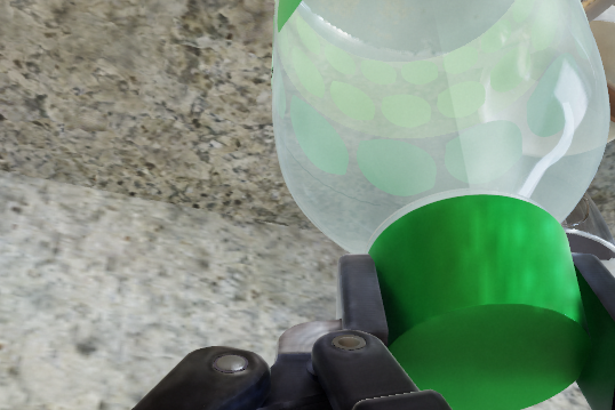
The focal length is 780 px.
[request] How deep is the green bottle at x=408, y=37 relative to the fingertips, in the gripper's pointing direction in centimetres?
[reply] 0.8 cm
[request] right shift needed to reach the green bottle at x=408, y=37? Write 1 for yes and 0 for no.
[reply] 0
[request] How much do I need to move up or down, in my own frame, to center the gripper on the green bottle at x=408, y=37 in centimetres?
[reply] 5.3 cm up
